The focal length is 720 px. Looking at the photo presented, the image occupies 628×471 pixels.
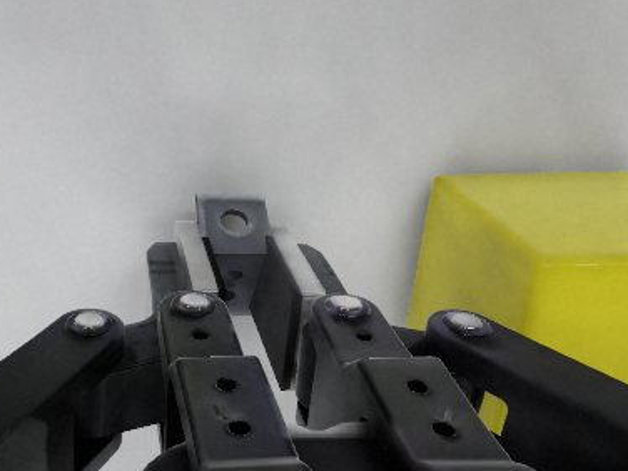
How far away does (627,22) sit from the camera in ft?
0.612

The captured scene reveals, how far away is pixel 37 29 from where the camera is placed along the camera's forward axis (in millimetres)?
149

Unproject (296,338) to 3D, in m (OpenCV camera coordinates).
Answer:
(-0.004, 0.020, 0.140)

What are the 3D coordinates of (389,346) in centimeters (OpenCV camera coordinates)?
(1.1, 1.8, 12.0)

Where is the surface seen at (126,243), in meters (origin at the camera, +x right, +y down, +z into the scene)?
(-0.047, 0.002, 0.175)

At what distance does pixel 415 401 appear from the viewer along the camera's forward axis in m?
0.099

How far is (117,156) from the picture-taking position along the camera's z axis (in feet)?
0.544

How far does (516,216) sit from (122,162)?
0.087 meters

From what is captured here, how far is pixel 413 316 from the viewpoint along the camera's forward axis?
0.200m

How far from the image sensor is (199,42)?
161mm

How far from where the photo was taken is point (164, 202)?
0.174 m

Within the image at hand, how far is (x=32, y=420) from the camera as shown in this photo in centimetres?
9.1

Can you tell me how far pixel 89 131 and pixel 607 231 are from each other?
0.363ft

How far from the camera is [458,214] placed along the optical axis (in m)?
0.176
